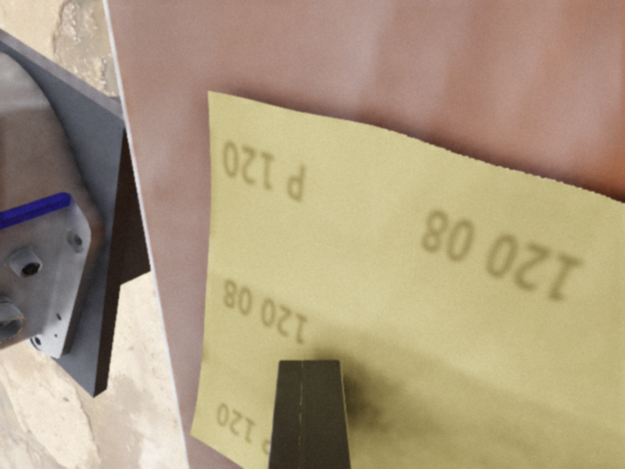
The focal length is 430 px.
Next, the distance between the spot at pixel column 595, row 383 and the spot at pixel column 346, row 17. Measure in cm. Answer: 7.1 cm.
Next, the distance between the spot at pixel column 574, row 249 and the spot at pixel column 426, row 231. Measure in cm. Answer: 2.2 cm.
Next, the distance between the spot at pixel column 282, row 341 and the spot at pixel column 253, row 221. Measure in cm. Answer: 3.0 cm.
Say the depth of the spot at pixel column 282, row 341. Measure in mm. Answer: 102 mm.
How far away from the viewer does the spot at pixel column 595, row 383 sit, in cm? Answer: 6.8 cm.
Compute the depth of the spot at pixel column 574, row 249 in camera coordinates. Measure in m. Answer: 0.063 m.
